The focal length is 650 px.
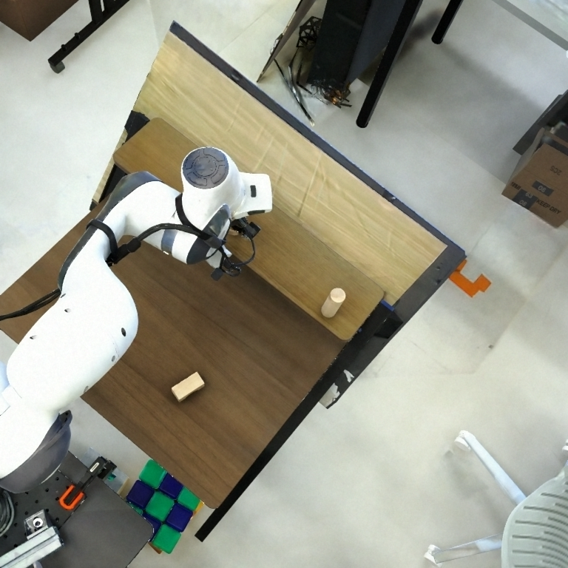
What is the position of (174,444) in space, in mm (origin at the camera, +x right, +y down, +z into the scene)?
(-220, 321, 1296)

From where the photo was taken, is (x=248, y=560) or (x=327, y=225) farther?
(x=248, y=560)

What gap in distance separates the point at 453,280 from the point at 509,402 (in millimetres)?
458

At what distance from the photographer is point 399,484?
2.023 meters

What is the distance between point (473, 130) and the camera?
100.60 inches

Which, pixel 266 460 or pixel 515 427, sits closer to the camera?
pixel 266 460

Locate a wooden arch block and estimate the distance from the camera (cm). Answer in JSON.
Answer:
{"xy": [188, 384], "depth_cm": 131.3}

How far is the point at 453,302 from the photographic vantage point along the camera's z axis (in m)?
2.275

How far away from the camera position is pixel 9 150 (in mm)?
2243

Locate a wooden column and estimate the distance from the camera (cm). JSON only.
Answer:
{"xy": [333, 308], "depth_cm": 124.2}

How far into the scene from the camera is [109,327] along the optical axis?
2.682 ft

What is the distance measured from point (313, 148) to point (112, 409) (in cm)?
66.6

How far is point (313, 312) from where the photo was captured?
1296 mm

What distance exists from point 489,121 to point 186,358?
178.7 cm

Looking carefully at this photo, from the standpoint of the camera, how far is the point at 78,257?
89.2 cm

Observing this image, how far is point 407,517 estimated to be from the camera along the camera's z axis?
1991 mm

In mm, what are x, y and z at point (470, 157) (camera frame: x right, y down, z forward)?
(724, -489, 2506)

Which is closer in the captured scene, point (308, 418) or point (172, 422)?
point (172, 422)

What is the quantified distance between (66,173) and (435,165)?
135.9cm
